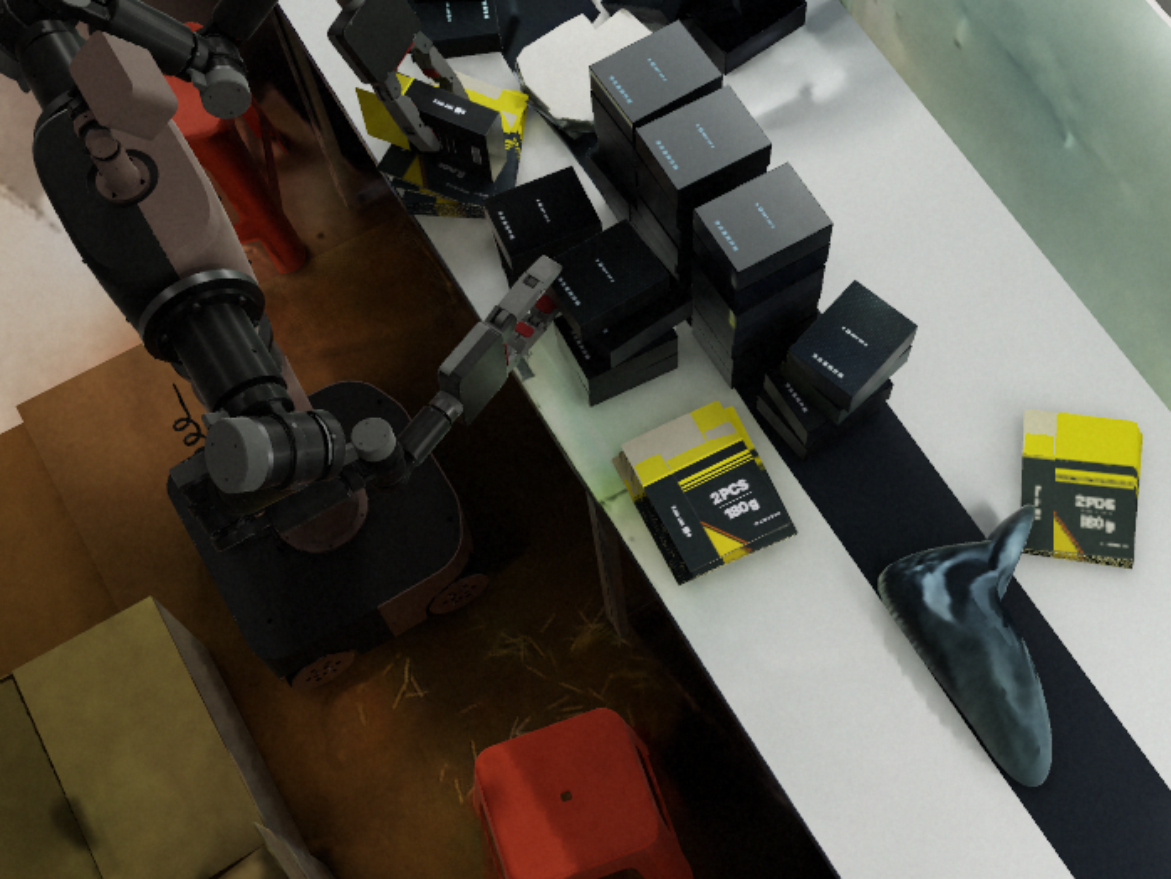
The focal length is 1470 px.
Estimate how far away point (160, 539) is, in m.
3.19
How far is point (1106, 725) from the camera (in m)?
2.31
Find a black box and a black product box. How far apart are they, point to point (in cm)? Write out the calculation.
Black box: at (599, 373), depth ≈ 239.7 cm
Black product box: at (623, 279), depth ≈ 233.8 cm
Gap in the image plane ≈ 14.9 cm
Depth gap = 239.7 − 233.8 = 5.9 cm
Total distance = √(gap in the image plane² + depth gap²) = √(14.9² + 5.9²) = 16.0 cm
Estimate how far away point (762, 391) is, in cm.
245.0
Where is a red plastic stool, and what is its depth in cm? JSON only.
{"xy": [601, 740], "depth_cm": 257.1}
